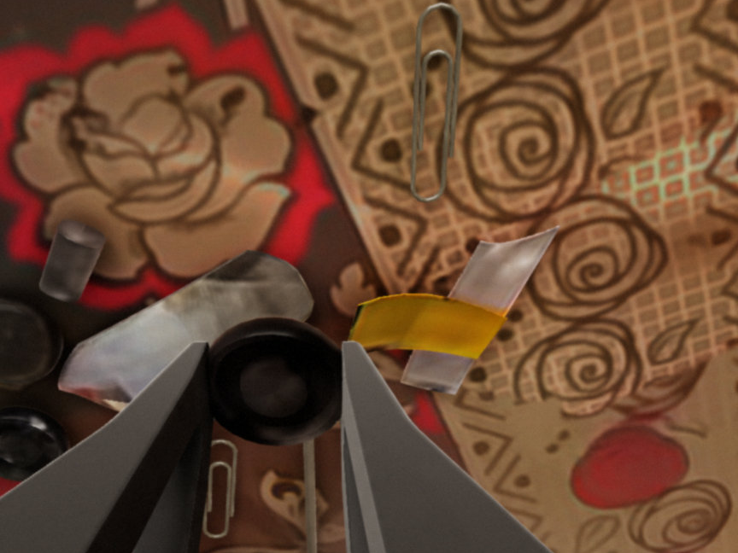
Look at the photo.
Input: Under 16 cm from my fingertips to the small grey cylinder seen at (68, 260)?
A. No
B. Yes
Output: B
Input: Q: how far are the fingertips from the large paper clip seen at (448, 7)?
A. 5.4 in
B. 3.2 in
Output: B
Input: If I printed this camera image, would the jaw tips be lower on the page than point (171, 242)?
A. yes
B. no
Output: A
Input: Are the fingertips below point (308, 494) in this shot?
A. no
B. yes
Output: A
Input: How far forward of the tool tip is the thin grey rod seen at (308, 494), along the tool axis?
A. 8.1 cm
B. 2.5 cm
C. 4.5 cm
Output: C
